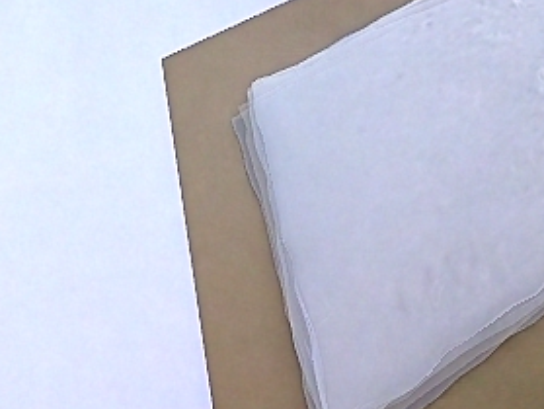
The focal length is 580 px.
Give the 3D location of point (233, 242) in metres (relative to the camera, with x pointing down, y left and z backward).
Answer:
(0.020, 0.022, -0.322)

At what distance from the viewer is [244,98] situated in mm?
347

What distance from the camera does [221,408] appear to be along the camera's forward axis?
0.297 m

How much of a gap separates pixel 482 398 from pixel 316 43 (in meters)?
0.205

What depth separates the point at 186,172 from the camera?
34.4 cm

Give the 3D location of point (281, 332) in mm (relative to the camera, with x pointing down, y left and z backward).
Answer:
(62, -4, -299)

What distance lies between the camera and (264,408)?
0.955 feet

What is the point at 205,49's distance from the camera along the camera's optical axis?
1.207 feet

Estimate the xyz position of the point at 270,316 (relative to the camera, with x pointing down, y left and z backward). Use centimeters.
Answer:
(5.6, 0.2, -30.3)

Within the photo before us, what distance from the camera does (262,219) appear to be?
1.050 feet

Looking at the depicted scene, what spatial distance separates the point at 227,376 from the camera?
301mm

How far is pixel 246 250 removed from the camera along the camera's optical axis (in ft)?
1.042

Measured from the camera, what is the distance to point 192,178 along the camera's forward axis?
34.2 cm
